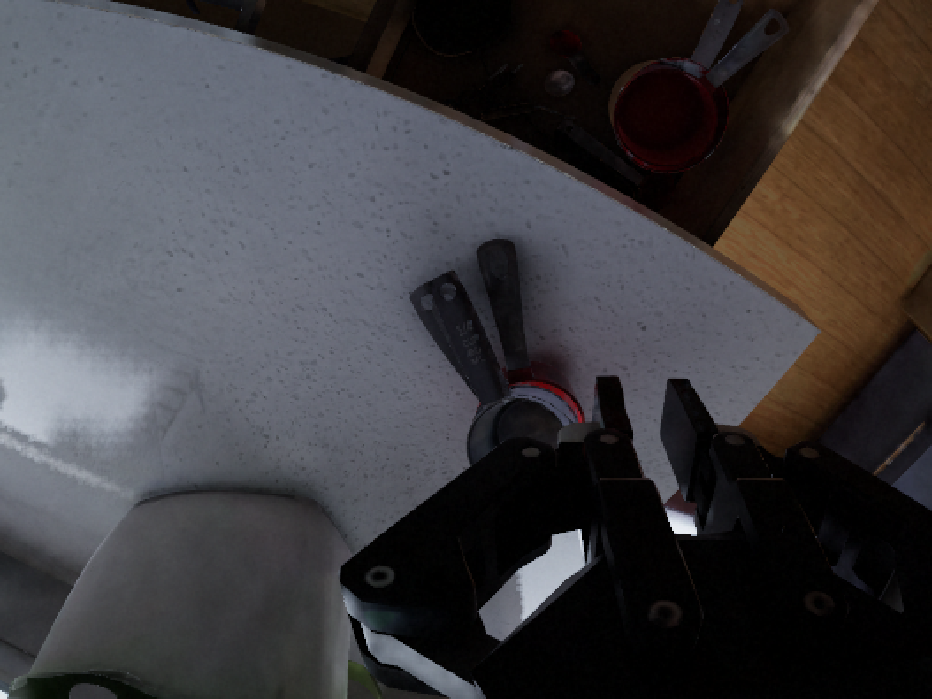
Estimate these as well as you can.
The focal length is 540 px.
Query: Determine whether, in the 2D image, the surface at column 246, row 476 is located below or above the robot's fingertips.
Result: below
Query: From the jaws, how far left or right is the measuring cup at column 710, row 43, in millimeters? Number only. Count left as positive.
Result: -82
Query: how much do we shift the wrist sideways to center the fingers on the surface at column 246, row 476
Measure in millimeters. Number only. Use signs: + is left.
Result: +252
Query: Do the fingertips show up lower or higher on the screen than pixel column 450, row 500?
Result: higher
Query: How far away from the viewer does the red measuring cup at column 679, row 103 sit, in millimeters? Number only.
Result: 351
